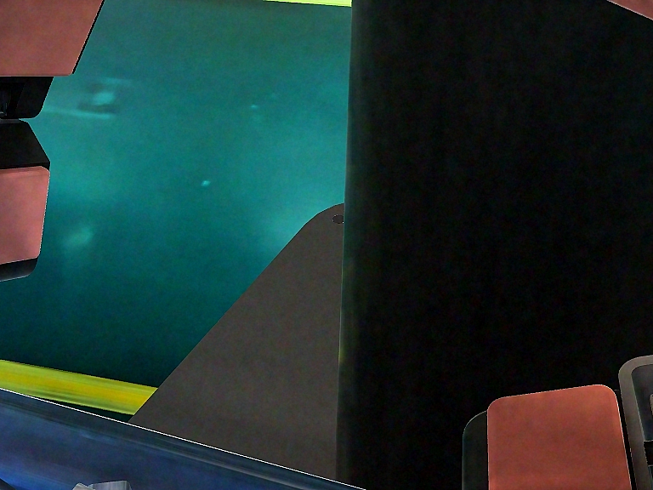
Taking 20 inches as the threshold, is the point at (630, 78) beyond it from the camera?
Answer:
no
Using depth, how far is the point at (405, 90) from the point at (277, 41)? I need it in inches.
Answer:
The distance of the point at (405, 90) from the point at (277, 41) is about 67.5 inches.
Estimate how far from the lens the point at (277, 41) is. I need it in inches.
Answer:
The point at (277, 41) appears at a camera distance of 77.4 inches.
How far does the camera sit from the point at (405, 90)? I need it in inches.
Answer:
The distance from the camera to the point at (405, 90) is 11.8 inches.
The point at (459, 103) and the point at (294, 172): which one is nearer to the camera?
Answer:
From the camera's viewpoint, the closer of the point at (459, 103) and the point at (294, 172) is the point at (459, 103).
